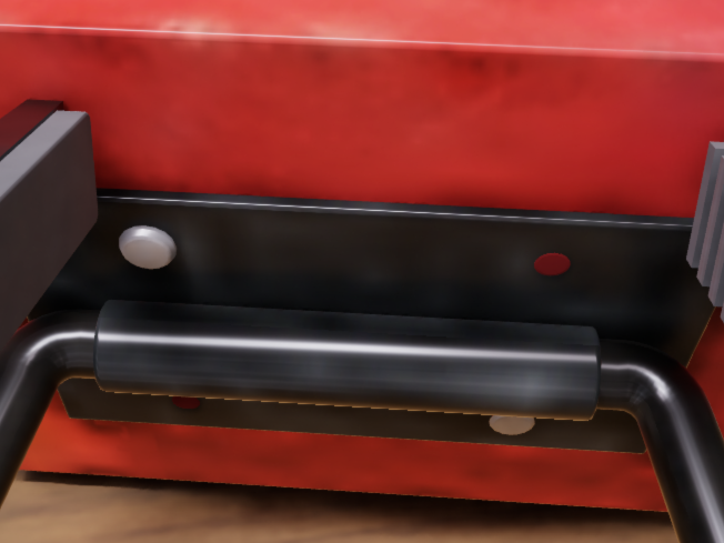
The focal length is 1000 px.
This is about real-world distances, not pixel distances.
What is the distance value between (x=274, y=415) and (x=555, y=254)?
5.0 cm

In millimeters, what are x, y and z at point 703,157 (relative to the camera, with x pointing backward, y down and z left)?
(-98, -11, -33)

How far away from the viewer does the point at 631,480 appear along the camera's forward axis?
0.492 feet

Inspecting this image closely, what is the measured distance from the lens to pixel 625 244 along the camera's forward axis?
10.6cm

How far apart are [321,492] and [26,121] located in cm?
9.3

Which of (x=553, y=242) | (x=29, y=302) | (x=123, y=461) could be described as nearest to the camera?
(x=29, y=302)

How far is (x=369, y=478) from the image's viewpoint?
6.09 inches

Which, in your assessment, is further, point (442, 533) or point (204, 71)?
point (442, 533)

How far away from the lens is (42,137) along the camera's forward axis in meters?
0.088

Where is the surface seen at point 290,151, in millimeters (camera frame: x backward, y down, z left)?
(-101, -12, 7)

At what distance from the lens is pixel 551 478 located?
0.151 m

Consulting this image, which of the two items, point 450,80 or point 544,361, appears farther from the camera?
point 544,361

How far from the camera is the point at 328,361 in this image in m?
0.114

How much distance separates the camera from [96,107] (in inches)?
3.84

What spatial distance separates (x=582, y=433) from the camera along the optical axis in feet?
0.450

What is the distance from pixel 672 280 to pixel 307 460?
0.065 m

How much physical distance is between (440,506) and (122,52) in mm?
99

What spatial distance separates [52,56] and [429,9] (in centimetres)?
3.5

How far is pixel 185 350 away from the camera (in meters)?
0.114

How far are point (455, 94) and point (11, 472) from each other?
6.5cm

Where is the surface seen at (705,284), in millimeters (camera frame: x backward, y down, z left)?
(-93, 1, -32)

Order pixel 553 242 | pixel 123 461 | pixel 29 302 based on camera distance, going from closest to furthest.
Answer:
pixel 29 302 → pixel 553 242 → pixel 123 461
